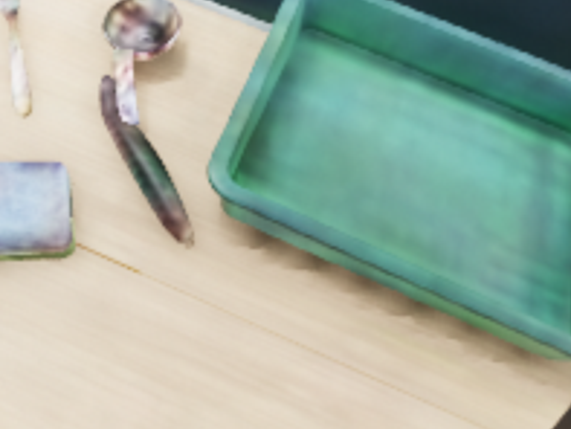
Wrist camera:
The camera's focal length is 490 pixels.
pixel (x=462, y=355) depth estimate: 43.7 cm.
the green plastic tray seen at (x=378, y=143) to pixel (x=24, y=256) dist: 33.7 cm.
the green plastic tray seen at (x=378, y=143) camera range: 49.7 cm.
measured depth of the metal utensil seen at (x=18, y=73): 39.1 cm.
